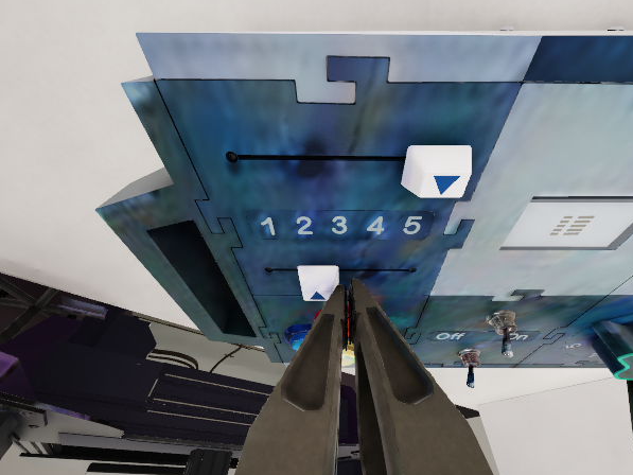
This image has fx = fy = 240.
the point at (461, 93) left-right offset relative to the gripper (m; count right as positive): +0.031
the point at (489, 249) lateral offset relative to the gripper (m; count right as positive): +0.065
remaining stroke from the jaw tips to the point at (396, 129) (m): 0.009
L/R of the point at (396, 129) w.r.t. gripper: right
